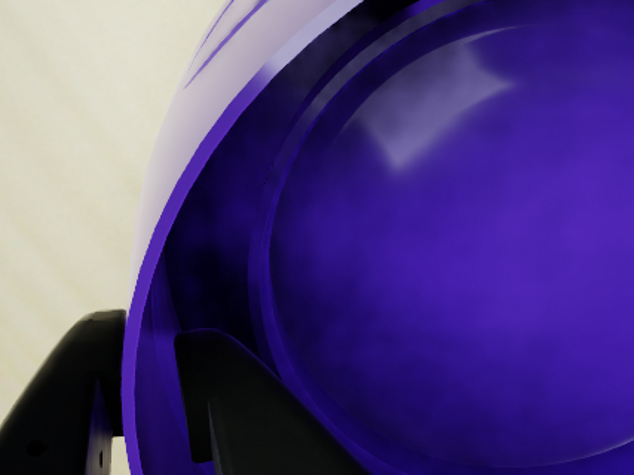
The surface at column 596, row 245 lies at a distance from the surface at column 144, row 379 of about six centimetres.
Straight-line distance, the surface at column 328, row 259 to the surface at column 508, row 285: two centimetres.
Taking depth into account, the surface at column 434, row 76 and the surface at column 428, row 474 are five centimetres apart.
